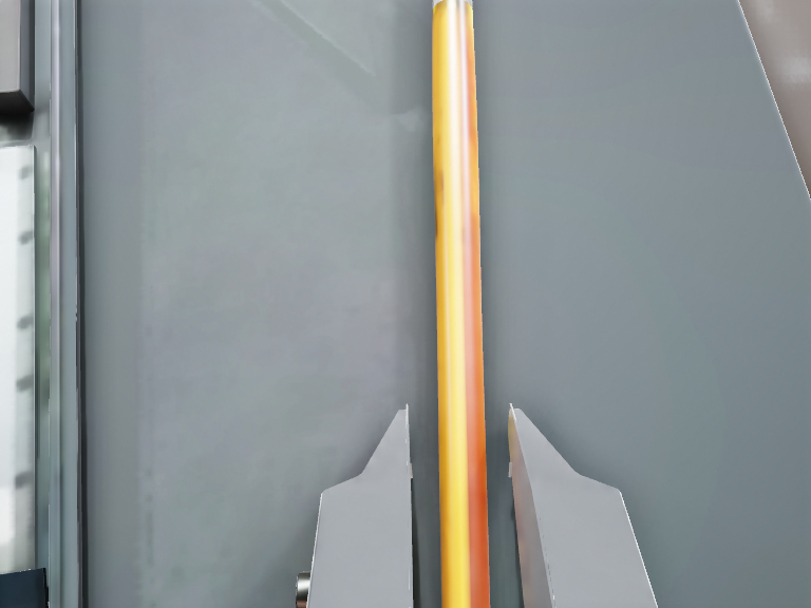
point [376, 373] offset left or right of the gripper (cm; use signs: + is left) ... 1.5
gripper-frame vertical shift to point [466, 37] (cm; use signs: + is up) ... 6.1
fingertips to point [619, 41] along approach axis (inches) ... 2.5
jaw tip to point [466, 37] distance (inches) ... 3.1
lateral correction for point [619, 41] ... right
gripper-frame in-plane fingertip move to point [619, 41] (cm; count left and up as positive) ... (-3.8, 5.8)
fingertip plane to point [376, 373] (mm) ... 7
